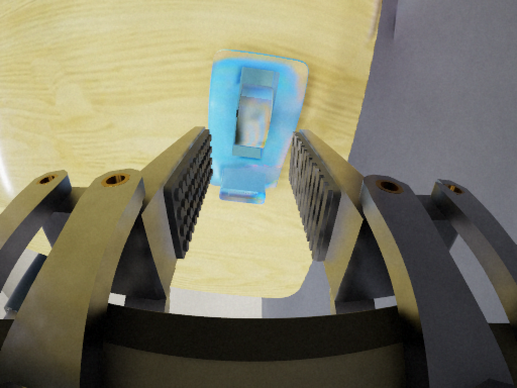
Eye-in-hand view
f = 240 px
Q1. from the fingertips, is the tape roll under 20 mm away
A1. No

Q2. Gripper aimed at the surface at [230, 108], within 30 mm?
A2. Yes

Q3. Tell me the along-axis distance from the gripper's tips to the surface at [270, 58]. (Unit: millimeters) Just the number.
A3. 44

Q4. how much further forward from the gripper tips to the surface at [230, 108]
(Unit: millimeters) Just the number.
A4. 43

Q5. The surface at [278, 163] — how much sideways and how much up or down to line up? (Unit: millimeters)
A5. 18 to the right / 28 down

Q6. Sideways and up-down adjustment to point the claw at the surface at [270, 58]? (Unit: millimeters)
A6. 10 to the right / 43 up

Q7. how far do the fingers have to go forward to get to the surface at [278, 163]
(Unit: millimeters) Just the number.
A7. 62

